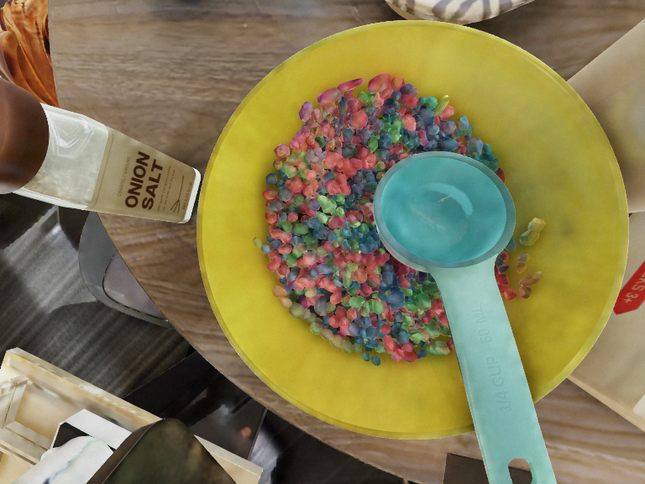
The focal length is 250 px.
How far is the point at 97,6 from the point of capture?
0.680ft

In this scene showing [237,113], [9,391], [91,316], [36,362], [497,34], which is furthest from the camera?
[91,316]

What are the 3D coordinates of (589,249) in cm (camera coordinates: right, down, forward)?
(10.9, 0.3, 10.3)

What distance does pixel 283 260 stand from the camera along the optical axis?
15.1 cm

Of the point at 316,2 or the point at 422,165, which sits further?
the point at 316,2

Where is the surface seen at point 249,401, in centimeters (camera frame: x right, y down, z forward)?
(-30.2, 65.4, 103.7)

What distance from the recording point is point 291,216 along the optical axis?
145mm

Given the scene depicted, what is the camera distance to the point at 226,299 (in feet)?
0.40

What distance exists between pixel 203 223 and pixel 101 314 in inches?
68.43

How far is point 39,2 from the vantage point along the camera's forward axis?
0.44 m

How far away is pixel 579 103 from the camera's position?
3.82 inches

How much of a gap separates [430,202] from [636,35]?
92 millimetres

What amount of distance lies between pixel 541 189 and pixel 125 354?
1.78 m

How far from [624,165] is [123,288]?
1.21 m

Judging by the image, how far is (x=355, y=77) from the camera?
126mm

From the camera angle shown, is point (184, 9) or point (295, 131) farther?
point (184, 9)

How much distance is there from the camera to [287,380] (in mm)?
115
